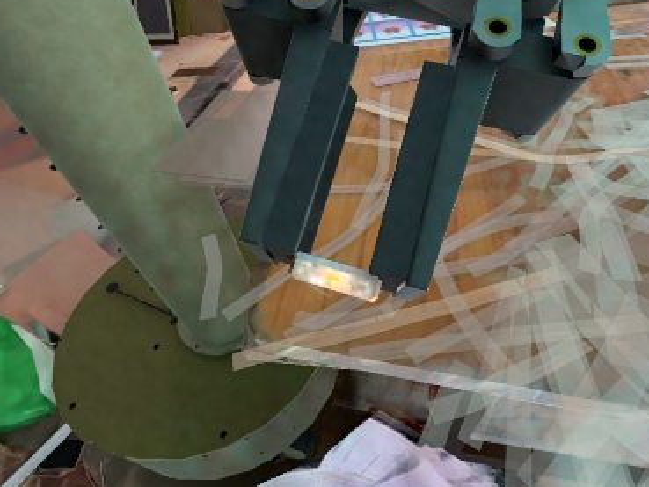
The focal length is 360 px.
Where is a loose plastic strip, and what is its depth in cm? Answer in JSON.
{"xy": [261, 352], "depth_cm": 21.4}
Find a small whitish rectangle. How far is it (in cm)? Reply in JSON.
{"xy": [328, 273], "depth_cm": 7.9}
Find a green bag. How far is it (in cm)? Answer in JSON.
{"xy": [0, 363], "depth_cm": 90.3}
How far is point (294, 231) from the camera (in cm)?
7.6
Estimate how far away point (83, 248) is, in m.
1.404
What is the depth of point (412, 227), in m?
0.076
